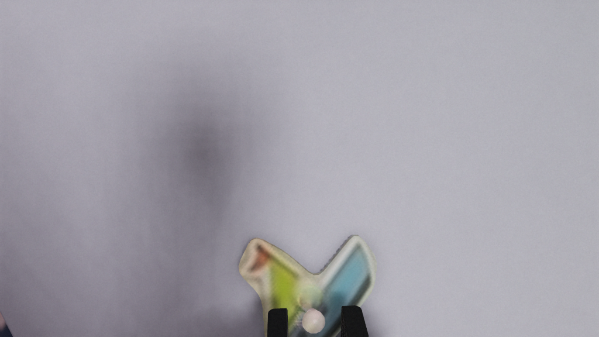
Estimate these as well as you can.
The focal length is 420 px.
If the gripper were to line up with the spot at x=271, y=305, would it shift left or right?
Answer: left
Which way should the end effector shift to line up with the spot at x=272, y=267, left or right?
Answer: left
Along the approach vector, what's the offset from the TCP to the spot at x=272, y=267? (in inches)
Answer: roughly 1 inch
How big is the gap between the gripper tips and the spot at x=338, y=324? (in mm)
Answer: roughly 20 millimeters
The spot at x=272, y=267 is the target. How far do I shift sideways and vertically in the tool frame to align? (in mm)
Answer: left 18 millimeters, up 15 millimeters
